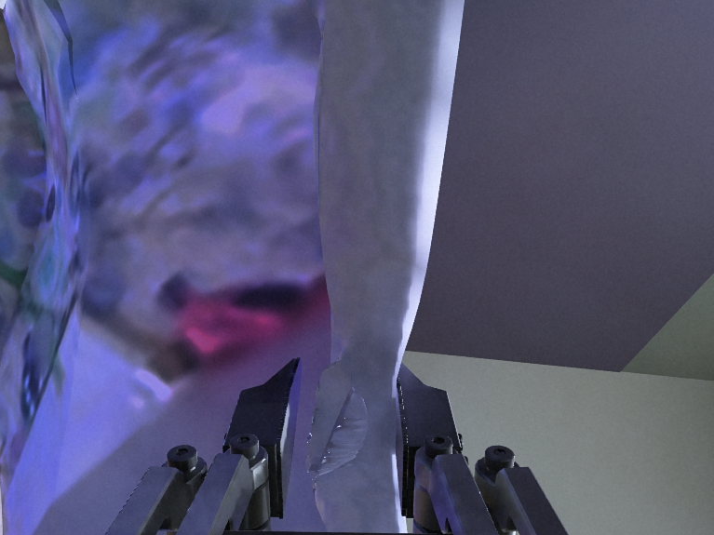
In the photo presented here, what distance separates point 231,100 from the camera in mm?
252

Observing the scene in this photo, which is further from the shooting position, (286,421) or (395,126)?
(286,421)

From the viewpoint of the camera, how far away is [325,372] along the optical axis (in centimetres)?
17.7

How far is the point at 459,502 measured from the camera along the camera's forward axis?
12.5 centimetres

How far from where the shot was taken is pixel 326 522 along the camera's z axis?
0.694ft

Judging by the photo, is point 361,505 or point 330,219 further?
point 361,505

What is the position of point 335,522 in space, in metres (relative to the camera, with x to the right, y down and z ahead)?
(-0.007, 0.079, 0.211)

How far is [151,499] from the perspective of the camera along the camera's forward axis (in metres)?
0.13

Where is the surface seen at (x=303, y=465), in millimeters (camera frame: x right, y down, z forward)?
(-19, 73, 251)

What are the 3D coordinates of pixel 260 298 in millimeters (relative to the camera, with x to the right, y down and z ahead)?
(-36, 12, 258)

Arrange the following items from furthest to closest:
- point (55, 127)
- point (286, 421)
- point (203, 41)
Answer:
1. point (55, 127)
2. point (203, 41)
3. point (286, 421)

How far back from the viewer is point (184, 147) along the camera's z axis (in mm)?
267

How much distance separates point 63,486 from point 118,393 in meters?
0.05

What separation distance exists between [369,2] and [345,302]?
66 millimetres

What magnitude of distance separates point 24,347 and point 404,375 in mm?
250

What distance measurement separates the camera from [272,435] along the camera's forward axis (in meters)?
0.16

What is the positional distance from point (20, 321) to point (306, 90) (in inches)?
9.11

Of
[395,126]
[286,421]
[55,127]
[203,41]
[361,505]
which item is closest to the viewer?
[395,126]

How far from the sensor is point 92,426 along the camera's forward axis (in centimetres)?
28.4

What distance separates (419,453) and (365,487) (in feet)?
0.19

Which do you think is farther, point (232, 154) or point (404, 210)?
point (232, 154)

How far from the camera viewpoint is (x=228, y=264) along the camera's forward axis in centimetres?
26.4

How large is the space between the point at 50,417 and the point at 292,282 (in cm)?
14.4
